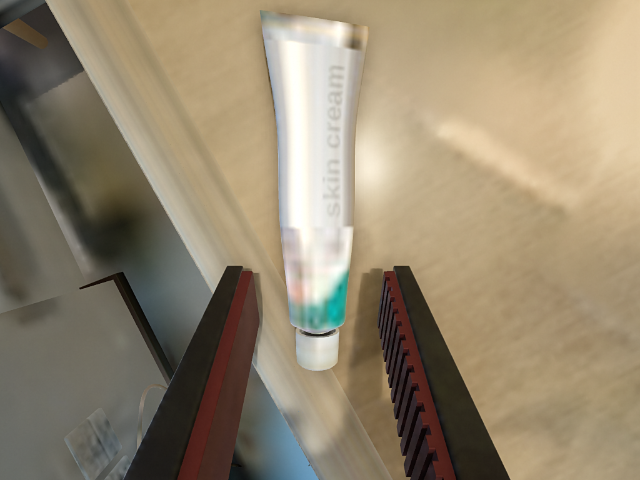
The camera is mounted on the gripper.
Taking depth into account, the spot at [140, 479] and the white ointment tube near [320, 80] are 11.2 cm apart.
The spot at [213, 426] lies at roughly 6.1 cm from the camera.
distance from the spot at [319, 339] to the spot at [213, 426] is roughly 5.1 cm
Between the spot at [298, 329] and the spot at [140, 479], the lens is nearest to the spot at [140, 479].
